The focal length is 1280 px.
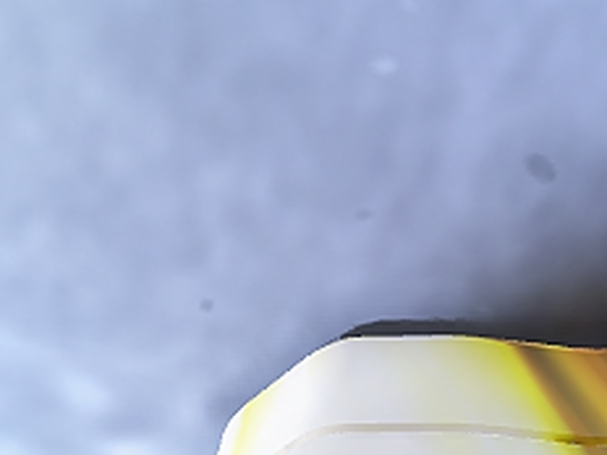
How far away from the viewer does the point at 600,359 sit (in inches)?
4.09

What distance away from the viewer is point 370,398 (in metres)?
0.10

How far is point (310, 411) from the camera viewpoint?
101 millimetres

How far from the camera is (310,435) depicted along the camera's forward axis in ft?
0.33

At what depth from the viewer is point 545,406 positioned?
0.326 ft

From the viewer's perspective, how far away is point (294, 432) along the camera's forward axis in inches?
3.98

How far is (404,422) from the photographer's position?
0.322ft
